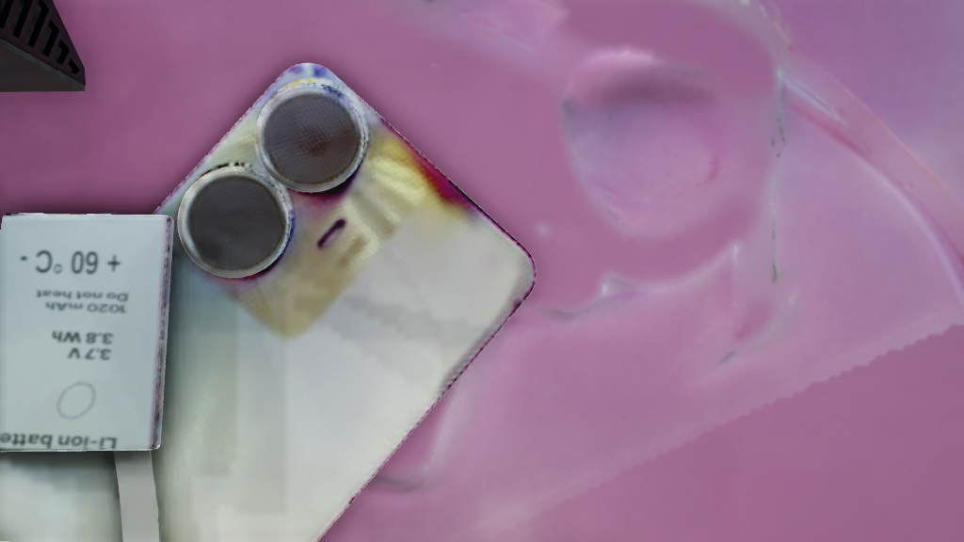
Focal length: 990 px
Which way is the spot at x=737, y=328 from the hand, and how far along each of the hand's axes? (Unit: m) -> Right by 0.149 m; down by 0.001 m; forward by 0.042 m
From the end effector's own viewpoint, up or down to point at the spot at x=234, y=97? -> Up
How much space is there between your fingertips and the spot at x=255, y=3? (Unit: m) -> 0.085 m
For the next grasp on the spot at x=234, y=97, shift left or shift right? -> Right
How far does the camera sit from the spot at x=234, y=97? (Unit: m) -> 0.224 m
